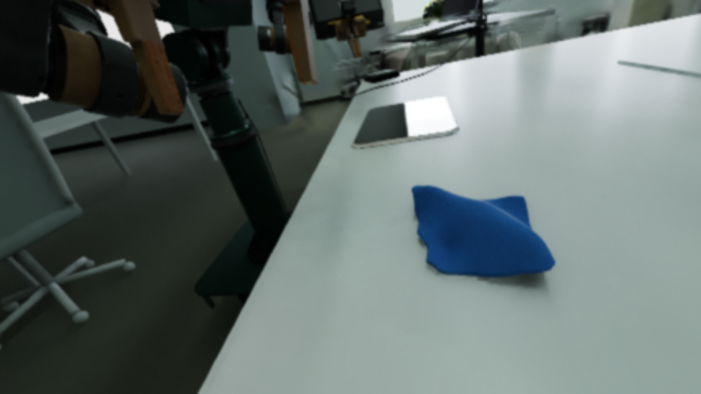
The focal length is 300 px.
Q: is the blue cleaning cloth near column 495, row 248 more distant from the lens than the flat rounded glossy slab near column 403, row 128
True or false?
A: False
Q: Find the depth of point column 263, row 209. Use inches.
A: 41.6 inches
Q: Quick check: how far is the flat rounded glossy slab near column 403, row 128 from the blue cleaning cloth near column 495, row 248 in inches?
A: 13.5 inches
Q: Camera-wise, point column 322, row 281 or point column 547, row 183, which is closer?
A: Point column 322, row 281
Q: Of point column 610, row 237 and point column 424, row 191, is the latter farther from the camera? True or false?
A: True
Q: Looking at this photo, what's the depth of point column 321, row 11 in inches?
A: 24.4 inches
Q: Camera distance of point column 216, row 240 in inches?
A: 73.7 inches
